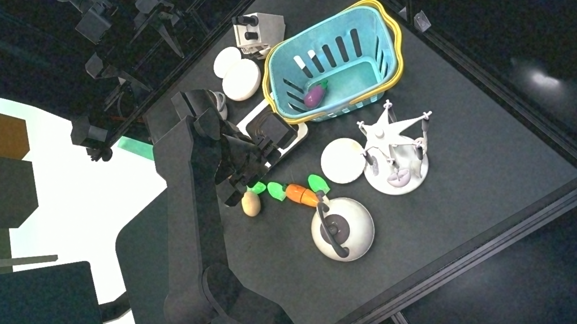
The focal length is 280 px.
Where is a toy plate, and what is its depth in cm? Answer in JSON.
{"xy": [334, 159], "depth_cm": 61.1}
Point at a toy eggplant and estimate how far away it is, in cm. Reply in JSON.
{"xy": [315, 96], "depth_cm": 62.8}
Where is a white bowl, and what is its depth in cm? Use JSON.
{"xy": [241, 71], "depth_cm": 77.8}
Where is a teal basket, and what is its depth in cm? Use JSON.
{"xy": [350, 84], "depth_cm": 63.4}
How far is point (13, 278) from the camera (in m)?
0.995
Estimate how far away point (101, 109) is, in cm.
102.9
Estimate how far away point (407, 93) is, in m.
0.578
